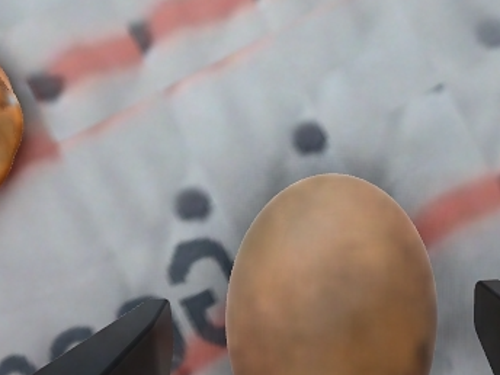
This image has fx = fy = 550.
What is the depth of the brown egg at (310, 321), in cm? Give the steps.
Real size ≈ 4.0 cm
Opposite edges: (225, 321), (437, 321)
Size in the image = 437 - 225 = 212 px
Depth = focal length · real size / size in the image = 550 · 4.0 / 212 = 10.4 cm
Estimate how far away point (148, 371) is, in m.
0.089
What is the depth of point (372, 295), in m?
0.096
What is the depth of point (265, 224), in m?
0.108
